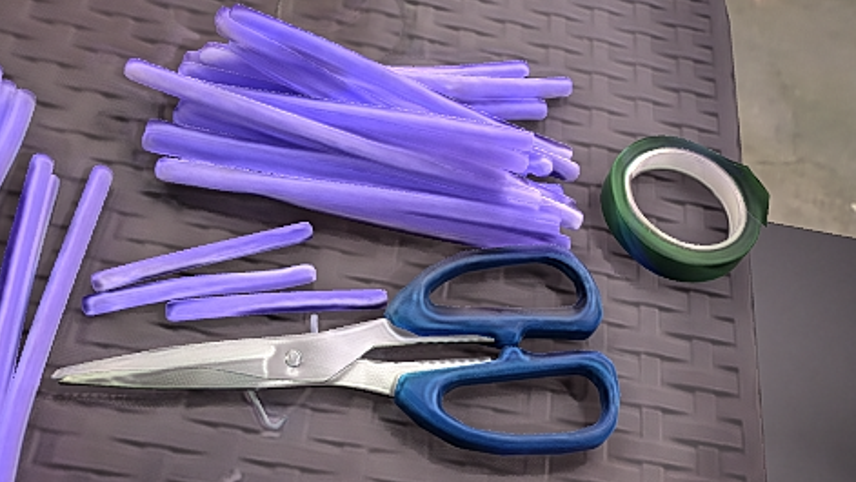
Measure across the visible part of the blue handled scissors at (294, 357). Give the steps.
True span ≈ 14.5 cm
Edges: (69, 365), (525, 350)
Apparent span = √((525 - 69)² + (365 - 350)²) = 456 px
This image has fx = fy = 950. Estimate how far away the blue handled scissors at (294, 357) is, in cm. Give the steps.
Distance from the camera = focal length × true span / apparent span = 950 × 14.5 / 456 = 30.2 cm
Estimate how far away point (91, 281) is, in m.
0.311
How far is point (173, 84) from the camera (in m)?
0.340
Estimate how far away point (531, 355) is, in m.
0.319
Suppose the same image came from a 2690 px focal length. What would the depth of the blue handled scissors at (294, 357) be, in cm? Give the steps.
Distance from the camera = focal length × true span / apparent span = 2690 × 14.5 / 456 = 85.5 cm
